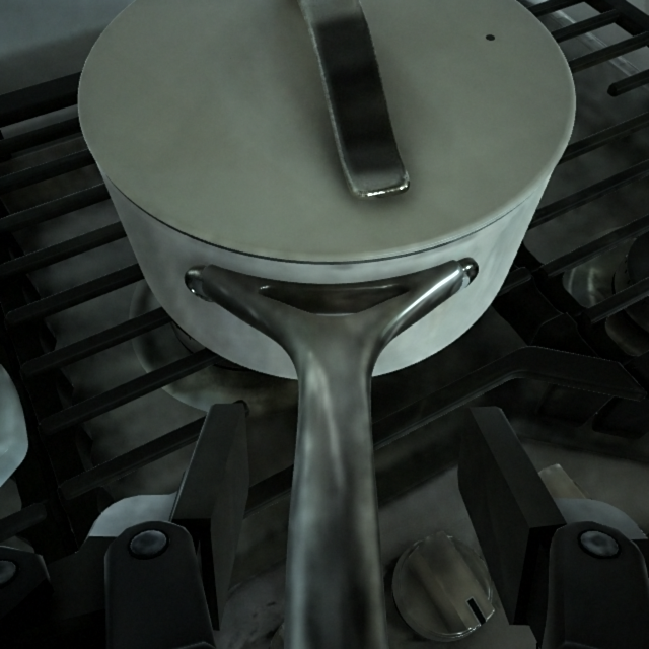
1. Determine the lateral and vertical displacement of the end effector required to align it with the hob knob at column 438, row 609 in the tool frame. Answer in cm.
You'd move 4.2 centimetres right and 13.6 centimetres down.
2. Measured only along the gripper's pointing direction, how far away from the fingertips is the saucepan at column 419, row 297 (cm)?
8.5 centimetres from the fingertips.
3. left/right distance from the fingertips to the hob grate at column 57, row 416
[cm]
Probably 13.3 centimetres left.
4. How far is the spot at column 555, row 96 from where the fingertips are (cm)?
18.0 centimetres in a straight line.
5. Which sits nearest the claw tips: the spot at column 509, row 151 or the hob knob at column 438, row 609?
My pick is the spot at column 509, row 151.
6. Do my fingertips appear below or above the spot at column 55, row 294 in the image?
The fingertips appear below the spot at column 55, row 294 in the image.
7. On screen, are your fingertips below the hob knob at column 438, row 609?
No.
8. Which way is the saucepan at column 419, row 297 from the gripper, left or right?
Should be right.
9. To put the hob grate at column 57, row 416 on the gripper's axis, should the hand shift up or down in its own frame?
Go down.
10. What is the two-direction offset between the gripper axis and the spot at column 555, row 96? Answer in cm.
It's 8.5 centimetres right and 6.5 centimetres up.
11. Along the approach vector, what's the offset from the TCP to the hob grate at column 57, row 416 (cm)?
13.9 centimetres in the pointing direction.
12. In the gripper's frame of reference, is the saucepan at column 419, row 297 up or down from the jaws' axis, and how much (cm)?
Moving 0.3 centimetres up aligns it.
